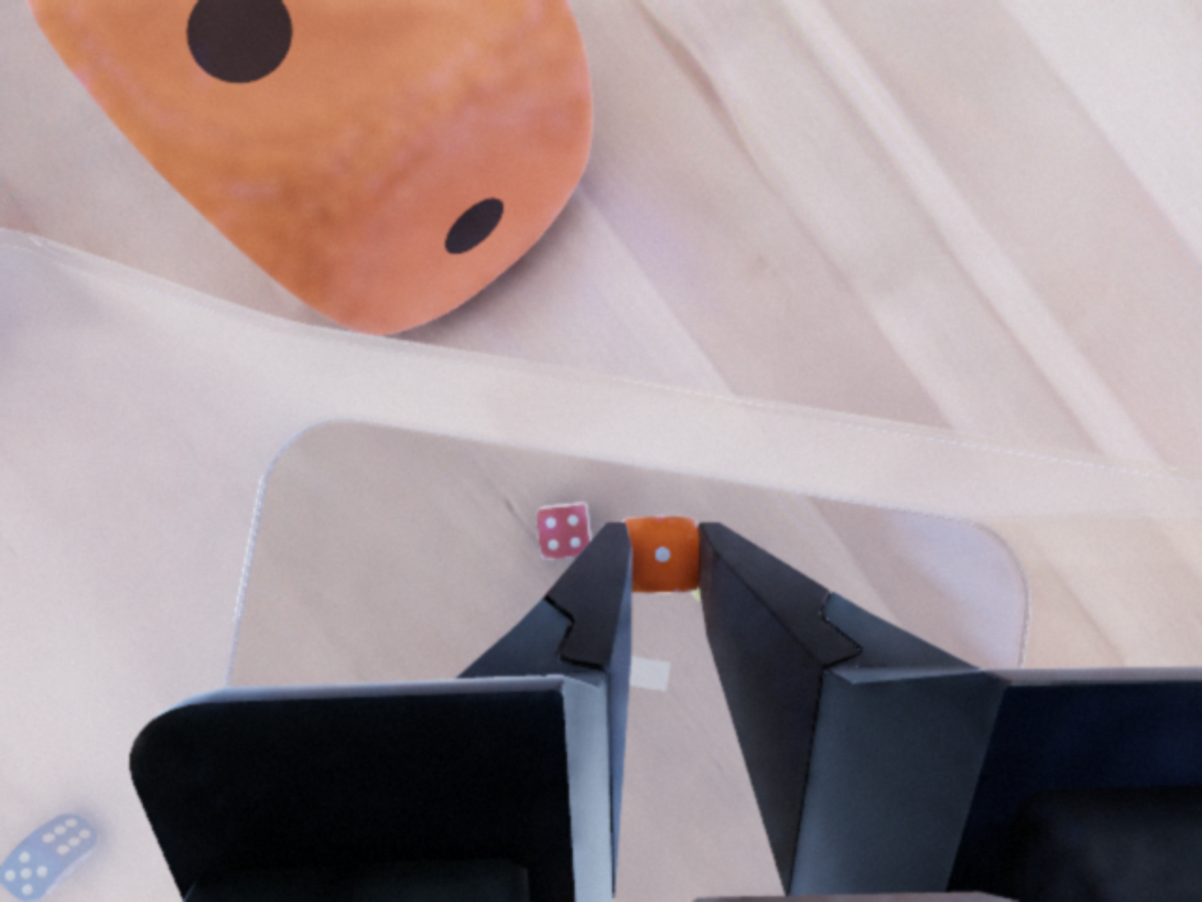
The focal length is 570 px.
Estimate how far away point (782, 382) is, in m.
0.173
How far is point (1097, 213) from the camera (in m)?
0.176
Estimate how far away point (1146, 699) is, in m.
0.036
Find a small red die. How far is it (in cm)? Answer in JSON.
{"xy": [553, 534], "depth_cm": 15.4}
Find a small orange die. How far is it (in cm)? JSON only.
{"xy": [673, 557], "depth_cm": 10.4}
